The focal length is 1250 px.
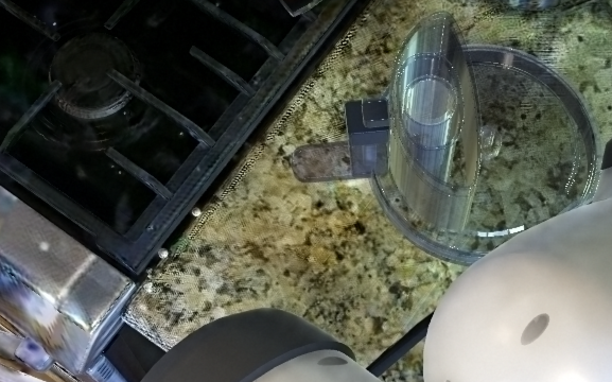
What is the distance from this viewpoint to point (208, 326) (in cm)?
46.2

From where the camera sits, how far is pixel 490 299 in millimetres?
421

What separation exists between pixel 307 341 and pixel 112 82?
70.4 cm

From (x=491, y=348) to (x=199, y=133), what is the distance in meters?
0.68

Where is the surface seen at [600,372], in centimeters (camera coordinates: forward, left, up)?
(40.0, -9.5, -5.9)

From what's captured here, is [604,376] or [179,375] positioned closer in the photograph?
[604,376]

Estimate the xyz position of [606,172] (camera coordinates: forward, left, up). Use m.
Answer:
(0.561, -0.135, 0.008)

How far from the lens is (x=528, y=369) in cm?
40.6

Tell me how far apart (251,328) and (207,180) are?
0.61 m

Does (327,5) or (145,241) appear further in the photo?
(327,5)

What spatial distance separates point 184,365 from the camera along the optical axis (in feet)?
1.46

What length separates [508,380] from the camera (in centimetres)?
41.0

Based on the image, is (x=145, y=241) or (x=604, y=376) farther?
(x=145, y=241)

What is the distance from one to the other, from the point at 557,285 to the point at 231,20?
728mm

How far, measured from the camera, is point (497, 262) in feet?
1.41

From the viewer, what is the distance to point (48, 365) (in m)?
1.12

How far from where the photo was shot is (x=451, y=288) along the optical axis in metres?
0.44
